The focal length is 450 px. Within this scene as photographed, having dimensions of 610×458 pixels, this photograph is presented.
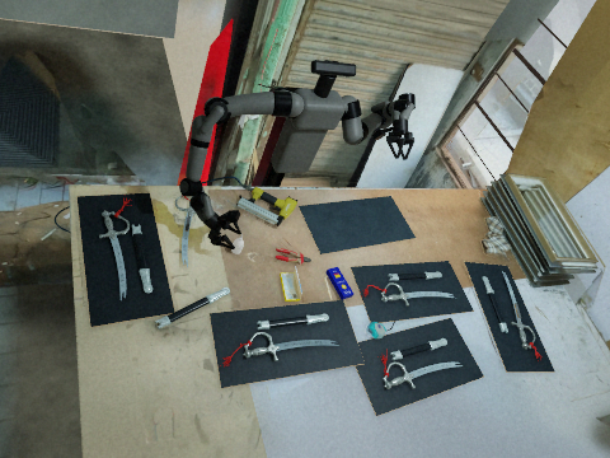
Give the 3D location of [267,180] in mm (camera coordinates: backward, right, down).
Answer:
(-2159, -181, -237)

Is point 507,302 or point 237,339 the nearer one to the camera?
point 237,339

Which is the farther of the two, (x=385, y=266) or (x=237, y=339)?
(x=385, y=266)

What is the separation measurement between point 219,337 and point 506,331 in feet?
4.015

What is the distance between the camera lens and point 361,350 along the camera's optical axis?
1.634m

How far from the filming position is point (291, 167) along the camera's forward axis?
195.2 cm

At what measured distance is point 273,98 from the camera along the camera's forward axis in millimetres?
1528

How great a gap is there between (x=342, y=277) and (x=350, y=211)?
0.386 meters

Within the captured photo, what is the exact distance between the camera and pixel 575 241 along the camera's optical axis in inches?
85.24

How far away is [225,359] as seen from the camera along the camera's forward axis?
144.2 cm

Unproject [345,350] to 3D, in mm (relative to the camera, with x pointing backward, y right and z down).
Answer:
(-1607, 144, 436)

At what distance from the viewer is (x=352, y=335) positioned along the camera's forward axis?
1.654m

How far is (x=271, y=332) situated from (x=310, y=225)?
537 mm

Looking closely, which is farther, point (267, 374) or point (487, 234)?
point (487, 234)

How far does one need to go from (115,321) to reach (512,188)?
6.250 ft

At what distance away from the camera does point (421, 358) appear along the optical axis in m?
1.700

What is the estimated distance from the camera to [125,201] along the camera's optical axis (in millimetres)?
1670

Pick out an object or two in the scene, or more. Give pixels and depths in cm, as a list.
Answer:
- dark board (355,220): 202.0 cm
- black board (126,238): 158.6 cm
